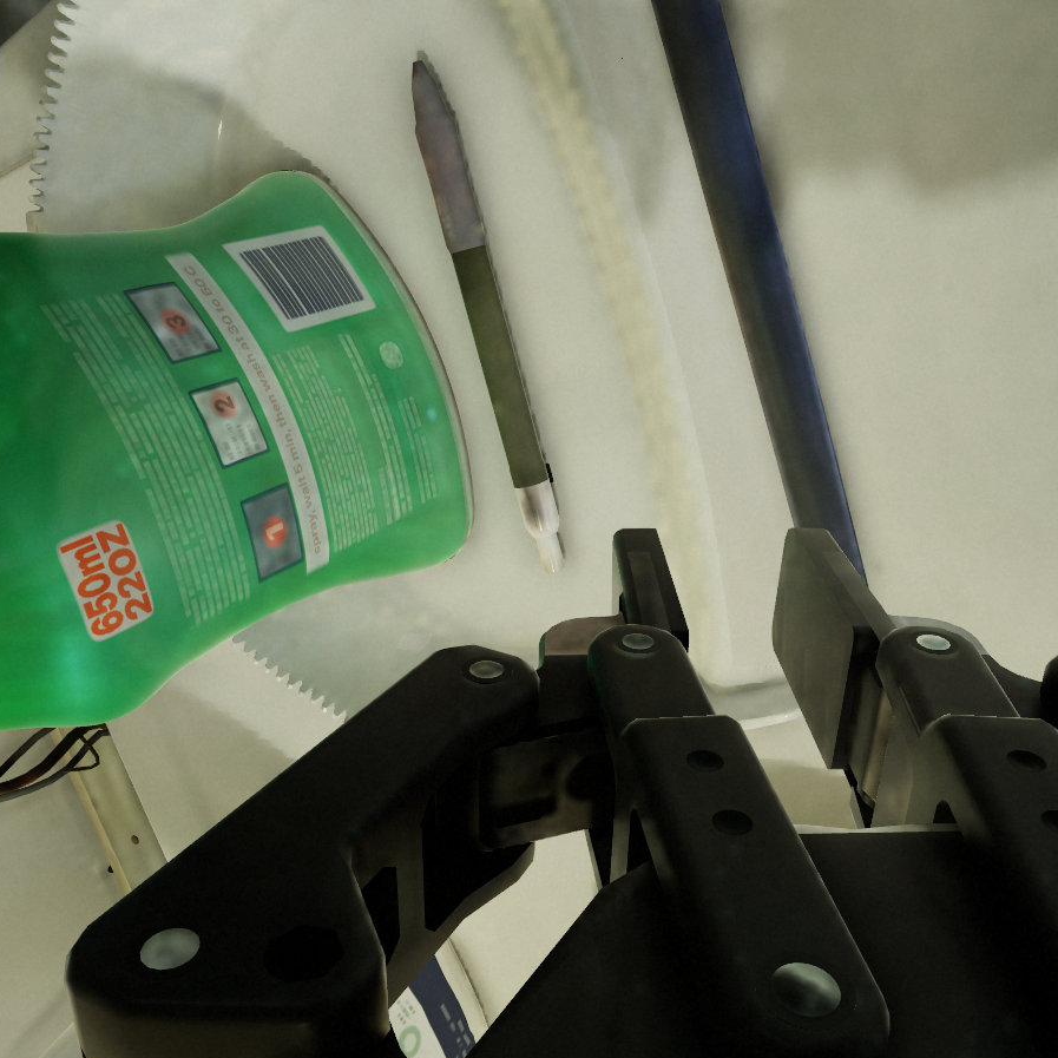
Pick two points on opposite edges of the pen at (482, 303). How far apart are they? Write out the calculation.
Physical span ≈ 14.2 cm
Endpoints: (416, 61), (557, 573)
Apparent span = √((557 - 416)² + (573 - 61)²) = 531 px
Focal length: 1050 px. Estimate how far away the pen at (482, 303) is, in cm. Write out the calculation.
Distance from the camera = focal length · physical span / apparent span = 1050 · 14.2 / 531 = 28.1 cm
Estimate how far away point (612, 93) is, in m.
0.250
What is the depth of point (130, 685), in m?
0.229
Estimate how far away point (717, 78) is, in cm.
24.3
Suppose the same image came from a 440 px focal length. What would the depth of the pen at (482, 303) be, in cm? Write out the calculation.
Distance from the camera = focal length · physical span / apparent span = 440 · 14.2 / 531 = 11.8 cm
